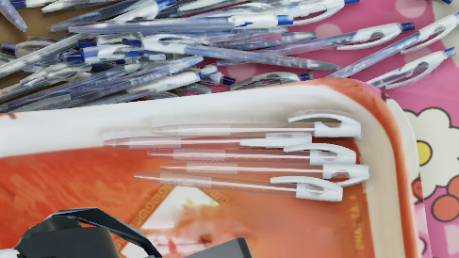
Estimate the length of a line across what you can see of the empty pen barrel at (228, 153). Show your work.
True size ≈ 13.7 cm
Edges: (147, 153), (356, 153)
Apparent size = 356 − 147 = 209 px
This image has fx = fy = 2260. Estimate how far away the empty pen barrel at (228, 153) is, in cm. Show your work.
Distance from the camera = focal length × true size / apparent size = 2260 × 13.7 / 209 = 148.1 cm
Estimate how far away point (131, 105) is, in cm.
148.1
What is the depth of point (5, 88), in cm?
150.3
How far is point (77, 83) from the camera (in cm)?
149.9
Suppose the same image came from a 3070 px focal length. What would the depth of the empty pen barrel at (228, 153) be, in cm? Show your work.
Distance from the camera = focal length × true size / apparent size = 3070 × 13.7 / 209 = 201.2 cm
